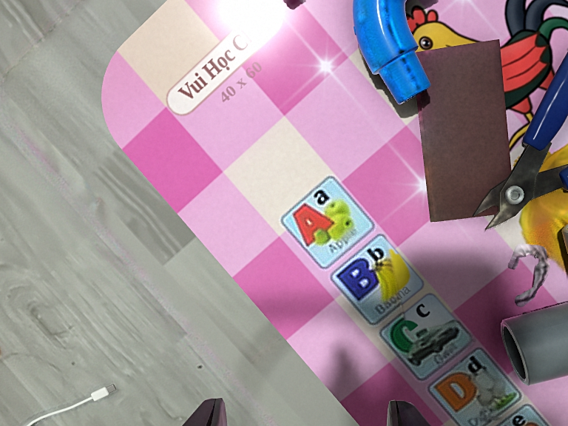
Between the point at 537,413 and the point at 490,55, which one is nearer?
the point at 490,55

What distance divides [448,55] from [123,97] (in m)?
0.14

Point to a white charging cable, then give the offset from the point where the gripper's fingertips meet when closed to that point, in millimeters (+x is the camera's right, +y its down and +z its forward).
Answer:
(100,393), offset (-192, 147, 473)

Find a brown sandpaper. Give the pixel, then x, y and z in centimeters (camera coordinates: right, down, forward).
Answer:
[476, 149], at (8.0, -2.6, 22.8)

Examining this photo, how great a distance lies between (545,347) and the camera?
0.695 ft

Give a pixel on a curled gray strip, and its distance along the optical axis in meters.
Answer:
(541,272), 0.232 meters

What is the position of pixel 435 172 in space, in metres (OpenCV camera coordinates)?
(0.063, -0.017, 0.231)

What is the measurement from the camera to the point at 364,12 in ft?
0.67

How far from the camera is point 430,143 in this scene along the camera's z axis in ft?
0.75

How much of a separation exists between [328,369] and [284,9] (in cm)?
15.7

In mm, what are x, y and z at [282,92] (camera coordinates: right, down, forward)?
(-1, -51, 233)

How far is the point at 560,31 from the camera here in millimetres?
222

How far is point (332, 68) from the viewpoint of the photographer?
230 mm

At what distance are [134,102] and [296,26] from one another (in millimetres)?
76

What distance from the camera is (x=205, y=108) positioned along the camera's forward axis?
9.30 inches

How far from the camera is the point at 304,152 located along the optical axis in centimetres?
23.6

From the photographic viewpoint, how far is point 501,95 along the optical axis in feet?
0.74

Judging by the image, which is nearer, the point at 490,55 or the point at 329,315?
the point at 490,55

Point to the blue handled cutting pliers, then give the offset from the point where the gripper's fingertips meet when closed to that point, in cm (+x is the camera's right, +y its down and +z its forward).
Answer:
(539, 130), offset (9.8, -7.0, 12.5)

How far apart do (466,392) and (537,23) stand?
15.9 centimetres
